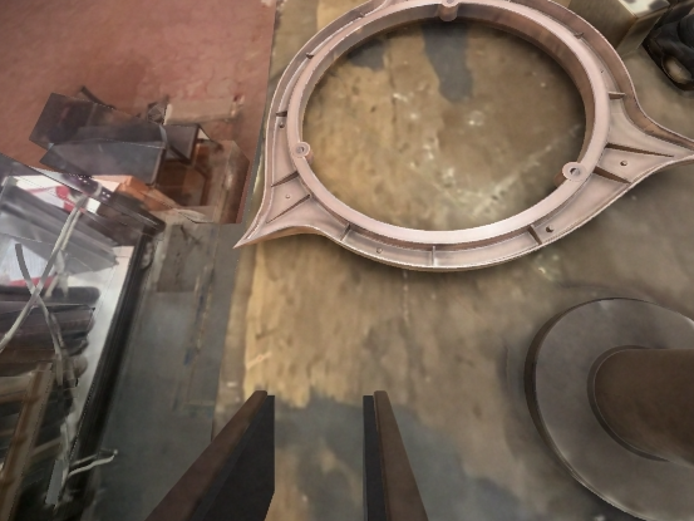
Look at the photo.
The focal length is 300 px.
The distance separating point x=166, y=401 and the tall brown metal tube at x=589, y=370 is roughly 126.6 cm.
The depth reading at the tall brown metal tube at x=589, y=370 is 14.3 cm.
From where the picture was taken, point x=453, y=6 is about 22.2 cm away.
